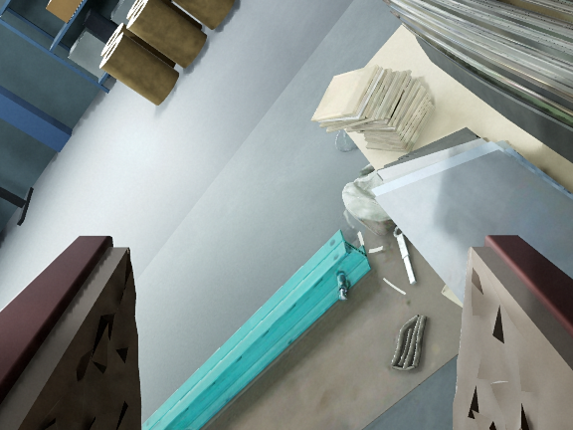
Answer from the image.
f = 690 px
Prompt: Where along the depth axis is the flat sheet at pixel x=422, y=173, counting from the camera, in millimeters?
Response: About 451 mm

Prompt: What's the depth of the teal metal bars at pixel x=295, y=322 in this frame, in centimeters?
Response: About 161 cm

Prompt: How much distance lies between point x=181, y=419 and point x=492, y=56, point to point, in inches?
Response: About 62 in

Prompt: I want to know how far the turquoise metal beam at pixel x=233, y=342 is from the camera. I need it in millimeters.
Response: About 1661 mm

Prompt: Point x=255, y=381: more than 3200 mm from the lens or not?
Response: No

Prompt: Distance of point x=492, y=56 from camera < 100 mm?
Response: No

